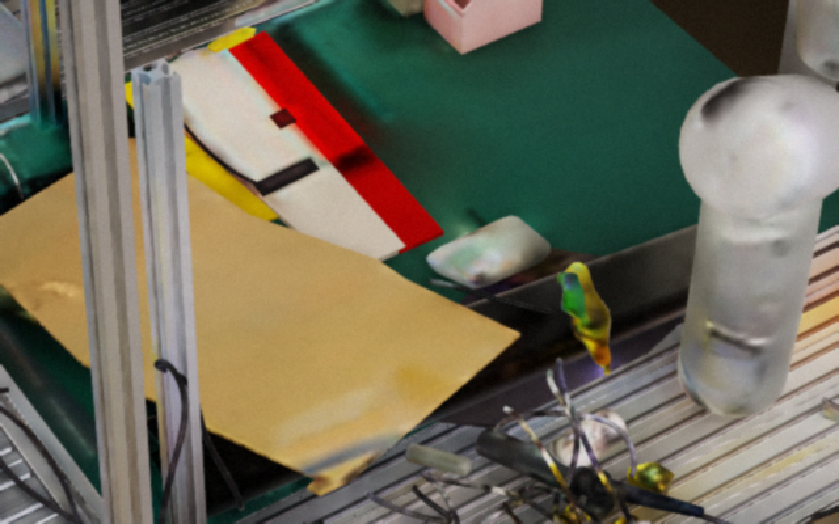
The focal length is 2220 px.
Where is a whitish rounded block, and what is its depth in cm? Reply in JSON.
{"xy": [490, 250], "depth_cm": 244.4}
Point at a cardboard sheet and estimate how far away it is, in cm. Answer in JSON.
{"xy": [333, 377], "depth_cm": 227.7}
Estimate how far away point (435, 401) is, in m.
2.249
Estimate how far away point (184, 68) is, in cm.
269.9
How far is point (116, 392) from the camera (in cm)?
166.4
